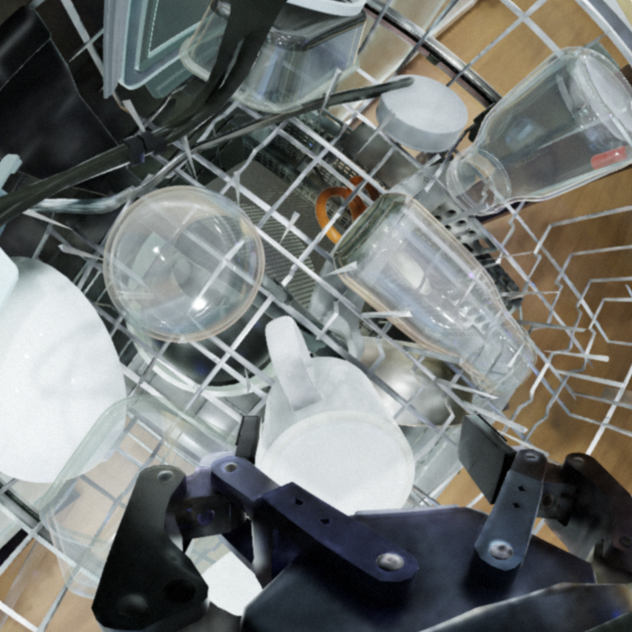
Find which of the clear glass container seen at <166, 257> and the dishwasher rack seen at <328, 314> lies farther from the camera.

The dishwasher rack.

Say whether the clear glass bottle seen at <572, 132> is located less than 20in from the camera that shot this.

Yes.

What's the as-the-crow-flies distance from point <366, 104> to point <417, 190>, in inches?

3.6in.

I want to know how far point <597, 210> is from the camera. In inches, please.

41.9in.

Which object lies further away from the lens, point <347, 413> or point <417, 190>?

Point <417, 190>.

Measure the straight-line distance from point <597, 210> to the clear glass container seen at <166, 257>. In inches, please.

55.7in.

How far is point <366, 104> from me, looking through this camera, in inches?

11.6in.

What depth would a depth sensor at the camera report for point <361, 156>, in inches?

18.8in.

